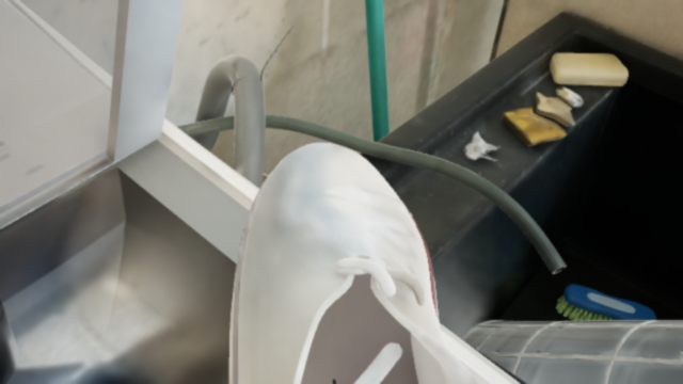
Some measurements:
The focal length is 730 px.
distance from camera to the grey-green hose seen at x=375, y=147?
0.661 metres
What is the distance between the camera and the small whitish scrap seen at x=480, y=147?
0.739 metres
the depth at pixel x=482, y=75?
0.799 metres
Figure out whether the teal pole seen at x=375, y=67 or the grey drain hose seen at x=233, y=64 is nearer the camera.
the grey drain hose
